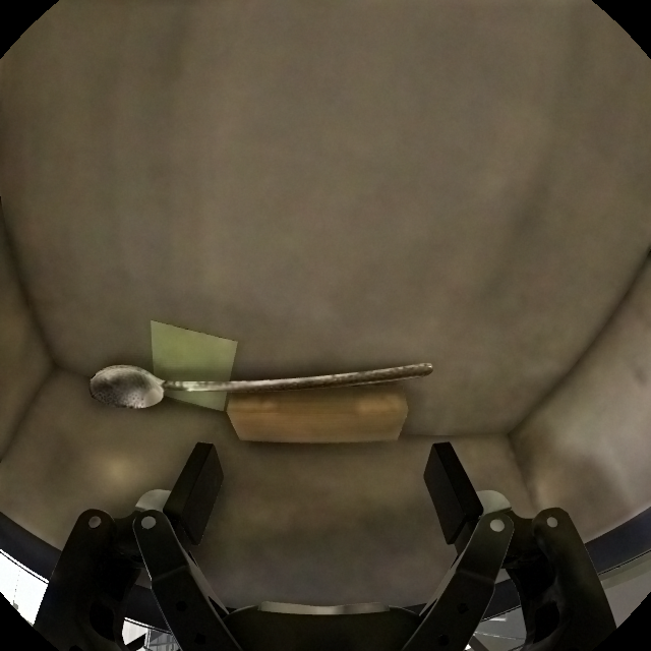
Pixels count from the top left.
Prompt: Camera distance of pixel column 575, row 410? Roughly is fine. Write numbers in words.
Response: Eleven centimetres

Prompt: i need the depth for the teaspoon @ column 119, row 392
Roughly is fine. Write numbers in words.
Response: Twelve centimetres

Prompt: Note to self: check how much farther pixel column 511, row 435 is from the camera than pixel column 220, row 179. Roughly is fine. Write numbers in words.
Response: Nine centimetres

Prompt: What distance is pixel column 372, row 538 from the camera at? Roughly is fine. Write numbers in words.
Response: Eleven centimetres

Prompt: Between pixel column 407, row 68 and pixel column 35, row 306, what's closest to the camera?
Response: Pixel column 407, row 68

Prompt: Is the separation between pixel column 192, row 500 and the camera under 15 centimetres?
Response: Yep

Prompt: Let me check the distance from pixel column 192, row 500 to the teaspoon @ column 119, row 392. Roughly is fine. Write numbers in words.
Response: Eight centimetres

Prompt: What's the length of the vector from pixel column 372, row 538 to pixel column 35, row 306? Roughly is fine. Write numbers in words.
Response: Twenty centimetres

